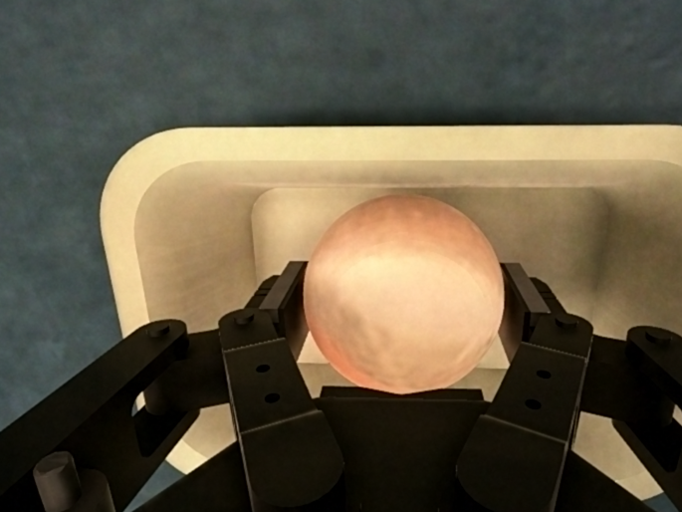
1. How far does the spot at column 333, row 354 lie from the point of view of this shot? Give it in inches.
5.2 inches
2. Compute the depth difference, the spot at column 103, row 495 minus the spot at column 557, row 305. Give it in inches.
-1.7 inches
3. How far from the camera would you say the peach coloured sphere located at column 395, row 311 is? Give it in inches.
4.6 inches
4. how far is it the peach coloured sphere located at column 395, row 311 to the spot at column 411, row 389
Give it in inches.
1.1 inches
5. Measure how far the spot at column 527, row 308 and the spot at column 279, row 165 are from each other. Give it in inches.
3.0 inches
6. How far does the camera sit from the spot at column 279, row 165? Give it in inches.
5.1 inches
